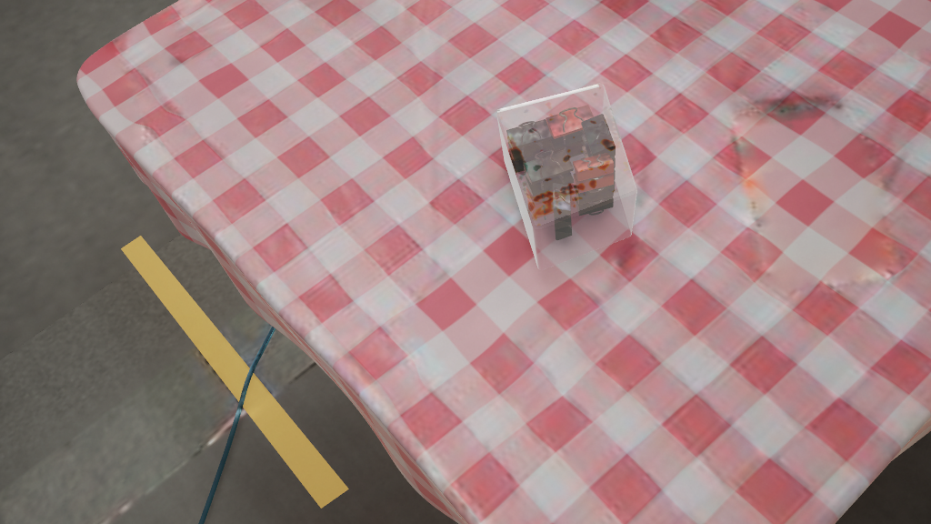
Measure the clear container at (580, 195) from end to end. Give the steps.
True size ≈ 11.8 cm
Opposite edges: (546, 97), (594, 249)
Apparent size = sqrt((594 - 546)^2 + (249 - 97)^2) = 159 px
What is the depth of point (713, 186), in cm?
69.0
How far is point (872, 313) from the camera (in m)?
0.615
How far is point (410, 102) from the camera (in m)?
0.778
